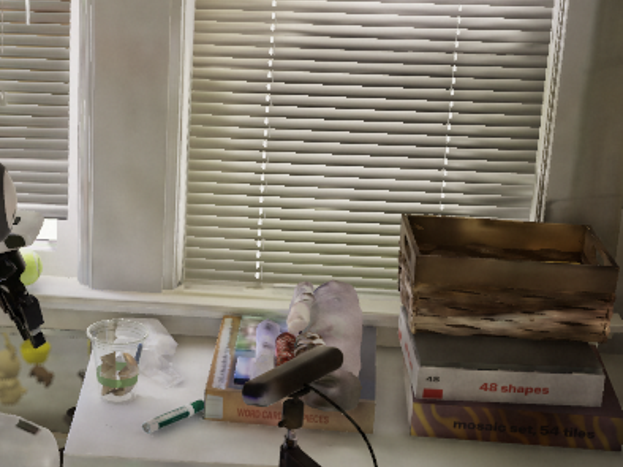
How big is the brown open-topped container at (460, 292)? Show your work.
Physical size ≈ 33.9 cm
Edge pixels: (396, 272), (616, 284)
Size in pixels = √((616 − 396)² + (284 − 272)²) = 220 px
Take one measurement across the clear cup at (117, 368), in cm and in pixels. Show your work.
Physical size ≈ 12.9 cm
Edge pixels: (117, 320), (117, 403)
Size in pixels = 403 − 320 = 83 px
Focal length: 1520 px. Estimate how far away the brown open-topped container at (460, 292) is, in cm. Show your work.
Distance from the camera = focal length × physical size ÷ size in pixels = 1520 × 33.9 ÷ 220 = 234.2 cm
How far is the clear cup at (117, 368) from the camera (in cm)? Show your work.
Distance from the camera = focal length × physical size ÷ size in pixels = 1520 × 12.9 ÷ 83 = 236.2 cm
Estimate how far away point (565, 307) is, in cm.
226.0
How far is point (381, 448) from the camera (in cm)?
218.1
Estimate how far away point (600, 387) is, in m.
2.19
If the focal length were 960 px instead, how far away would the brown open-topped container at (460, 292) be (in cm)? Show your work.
Distance from the camera = focal length × physical size ÷ size in pixels = 960 × 33.9 ÷ 220 = 147.9 cm
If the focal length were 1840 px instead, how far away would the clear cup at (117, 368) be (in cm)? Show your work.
Distance from the camera = focal length × physical size ÷ size in pixels = 1840 × 12.9 ÷ 83 = 286.0 cm
